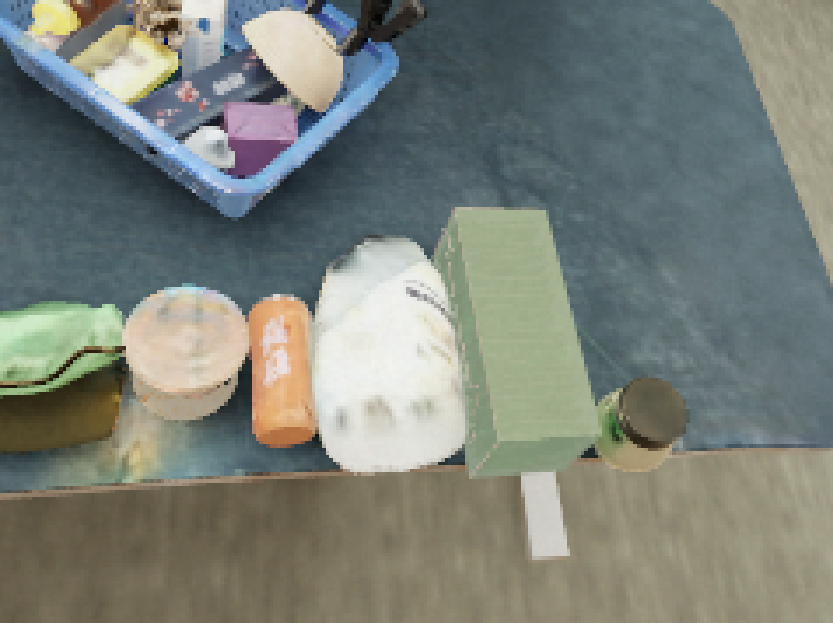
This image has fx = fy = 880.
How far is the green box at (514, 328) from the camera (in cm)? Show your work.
Real size: about 25.3 cm
Edges: (496, 210), (537, 471)
Apparent size = sqrt((537 - 496)^2 + (471 - 210)^2) = 264 px
Distance from the camera = focal length * real size / apparent size = 880 * 25.3 / 264 = 84.3 cm
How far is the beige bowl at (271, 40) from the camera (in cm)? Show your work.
Real size: about 10.1 cm
Edges: (263, 16), (337, 90)
Apparent size = sqrt((337 - 263)^2 + (90 - 16)^2) = 105 px
Distance from the camera = focal length * real size / apparent size = 880 * 10.1 / 105 = 84.6 cm
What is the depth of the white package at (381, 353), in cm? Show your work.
Real size: about 13.5 cm
Edges: (311, 360), (454, 346)
Apparent size = sqrt((454 - 311)^2 + (360 - 346)^2) = 144 px
Distance from the camera = focal length * real size / apparent size = 880 * 13.5 / 144 = 82.5 cm
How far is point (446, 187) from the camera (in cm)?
99.3
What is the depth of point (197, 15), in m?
0.875
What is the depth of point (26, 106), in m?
0.890
